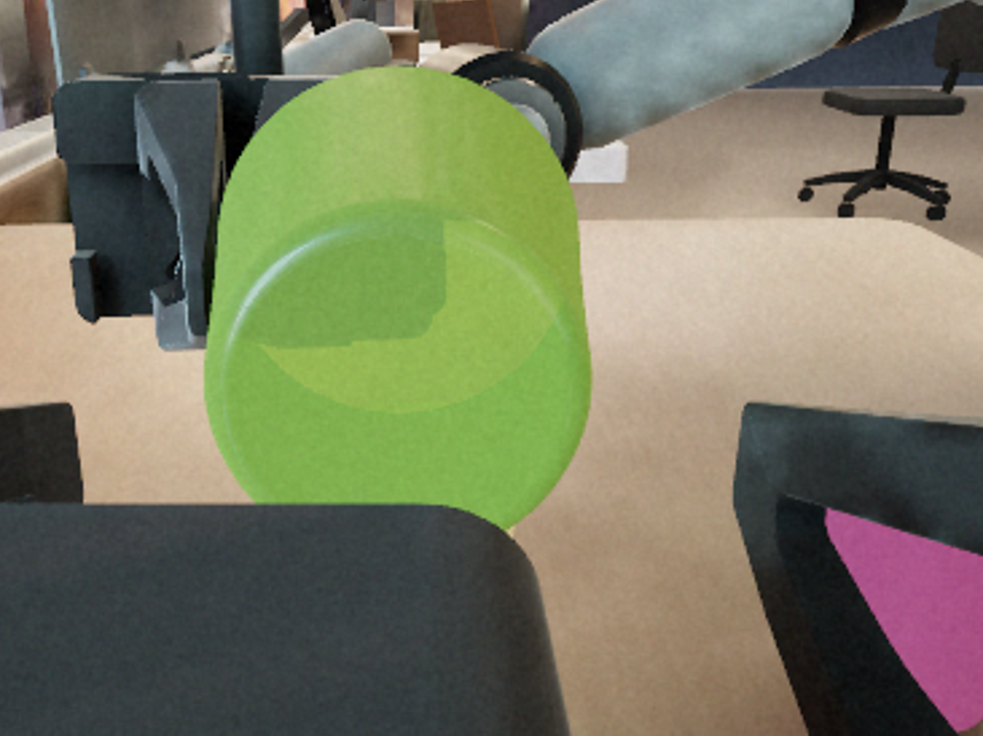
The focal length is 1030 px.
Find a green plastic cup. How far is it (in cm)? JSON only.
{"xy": [406, 243], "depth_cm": 13.8}
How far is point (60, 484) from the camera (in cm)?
12.3
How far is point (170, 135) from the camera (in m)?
0.226
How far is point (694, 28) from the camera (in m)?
0.392
